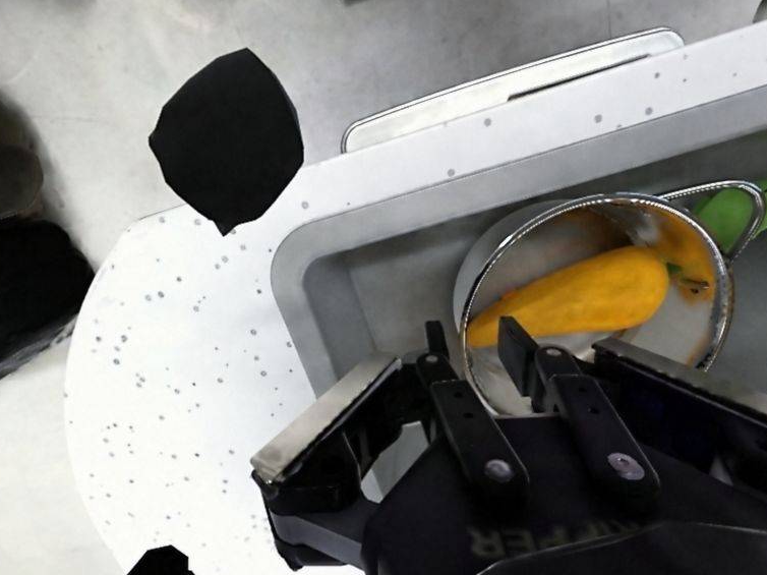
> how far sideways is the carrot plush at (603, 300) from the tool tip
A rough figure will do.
7 centimeters to the right.
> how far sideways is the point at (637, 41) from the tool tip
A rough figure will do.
12 centimeters to the right.
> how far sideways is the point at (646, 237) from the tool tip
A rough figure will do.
10 centimeters to the right.
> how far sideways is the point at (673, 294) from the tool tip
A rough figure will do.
12 centimeters to the right.
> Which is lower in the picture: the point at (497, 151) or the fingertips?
The fingertips.
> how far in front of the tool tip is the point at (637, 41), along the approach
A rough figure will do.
Approx. 13 centimeters.
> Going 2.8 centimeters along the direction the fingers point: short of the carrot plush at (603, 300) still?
No.
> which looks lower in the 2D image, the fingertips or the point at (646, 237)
The fingertips.
